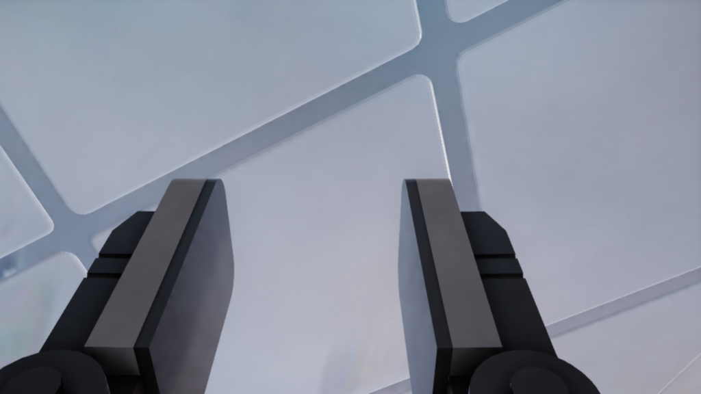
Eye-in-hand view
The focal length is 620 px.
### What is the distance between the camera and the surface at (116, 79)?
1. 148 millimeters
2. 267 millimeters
1

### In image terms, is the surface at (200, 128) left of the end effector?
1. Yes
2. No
1

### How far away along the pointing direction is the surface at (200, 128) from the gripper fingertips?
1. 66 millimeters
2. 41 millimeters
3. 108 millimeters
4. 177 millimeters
1

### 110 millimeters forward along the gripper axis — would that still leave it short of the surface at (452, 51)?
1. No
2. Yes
1

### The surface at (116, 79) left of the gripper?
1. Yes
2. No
1

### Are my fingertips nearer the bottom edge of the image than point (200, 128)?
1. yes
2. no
1

